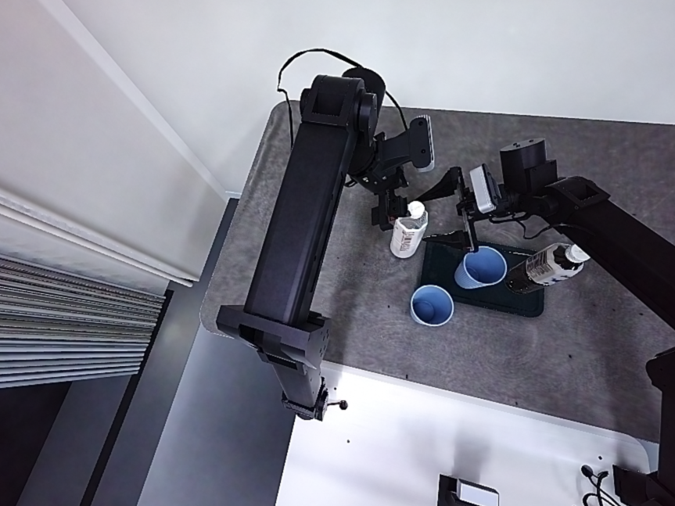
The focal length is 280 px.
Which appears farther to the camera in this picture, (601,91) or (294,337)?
(601,91)

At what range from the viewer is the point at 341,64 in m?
0.78

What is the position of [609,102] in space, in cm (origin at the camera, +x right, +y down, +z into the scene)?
(69.9, -38.8, 73.4)

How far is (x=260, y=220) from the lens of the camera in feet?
2.58

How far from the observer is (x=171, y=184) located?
1253mm

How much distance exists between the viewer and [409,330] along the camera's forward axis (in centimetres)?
64.8

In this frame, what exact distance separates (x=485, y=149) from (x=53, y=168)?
1264mm

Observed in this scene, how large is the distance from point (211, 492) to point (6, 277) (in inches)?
45.83

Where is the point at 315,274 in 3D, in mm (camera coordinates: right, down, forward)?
(-23, 22, 273)

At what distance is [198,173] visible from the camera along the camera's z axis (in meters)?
1.41

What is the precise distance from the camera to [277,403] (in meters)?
1.31

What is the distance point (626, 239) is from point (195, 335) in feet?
5.37

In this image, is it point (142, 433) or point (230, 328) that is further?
point (142, 433)

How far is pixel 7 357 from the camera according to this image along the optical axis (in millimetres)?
872

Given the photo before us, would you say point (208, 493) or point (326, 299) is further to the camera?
point (208, 493)

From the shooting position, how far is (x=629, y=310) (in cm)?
61.7

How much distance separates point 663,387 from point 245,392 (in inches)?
55.41

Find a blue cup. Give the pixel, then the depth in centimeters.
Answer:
(483, 268), 63.8 centimeters
